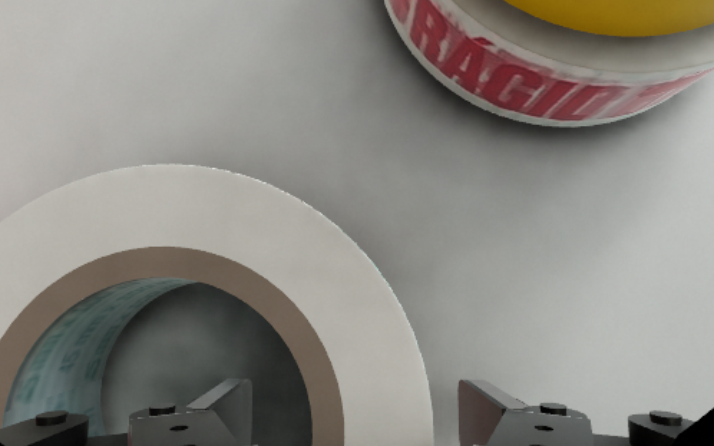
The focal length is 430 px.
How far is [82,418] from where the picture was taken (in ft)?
0.264

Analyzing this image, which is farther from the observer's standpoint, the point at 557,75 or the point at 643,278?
the point at 643,278

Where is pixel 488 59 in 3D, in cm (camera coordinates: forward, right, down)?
(13.7, 4.0, -5.0)

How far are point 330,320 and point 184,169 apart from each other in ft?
0.184

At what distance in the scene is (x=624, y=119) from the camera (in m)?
0.165

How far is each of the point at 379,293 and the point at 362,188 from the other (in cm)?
5.8

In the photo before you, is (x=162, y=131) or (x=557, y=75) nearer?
(x=557, y=75)

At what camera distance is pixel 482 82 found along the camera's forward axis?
149mm

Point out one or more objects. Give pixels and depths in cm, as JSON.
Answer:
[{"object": "red-lettered tape roll", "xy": [443, 17], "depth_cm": 13.6}]

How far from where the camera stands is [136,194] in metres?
0.115

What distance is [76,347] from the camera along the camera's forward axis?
12.9 centimetres

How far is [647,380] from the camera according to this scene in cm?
15.0

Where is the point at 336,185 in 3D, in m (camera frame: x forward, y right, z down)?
(0.161, -0.008, -0.013)

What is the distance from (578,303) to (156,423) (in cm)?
14.3

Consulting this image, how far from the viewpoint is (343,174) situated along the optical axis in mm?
161

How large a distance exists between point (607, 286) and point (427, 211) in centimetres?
6.9

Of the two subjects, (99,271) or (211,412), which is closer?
(211,412)

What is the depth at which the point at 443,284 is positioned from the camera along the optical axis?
155 millimetres
